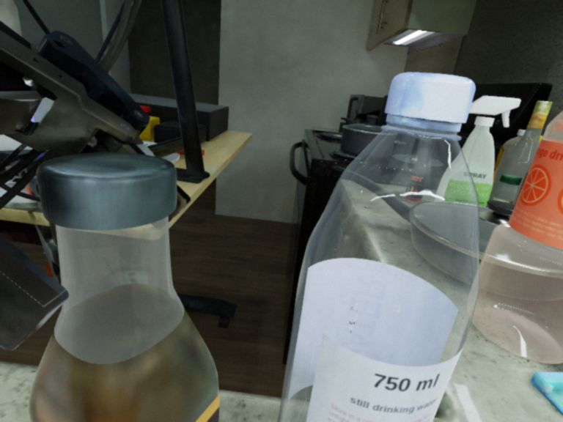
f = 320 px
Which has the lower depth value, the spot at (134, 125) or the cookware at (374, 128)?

spot at (134, 125)

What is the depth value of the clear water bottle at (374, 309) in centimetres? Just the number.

12

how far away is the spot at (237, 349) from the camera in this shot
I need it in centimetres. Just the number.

140

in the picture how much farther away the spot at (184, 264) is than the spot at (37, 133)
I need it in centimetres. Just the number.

186

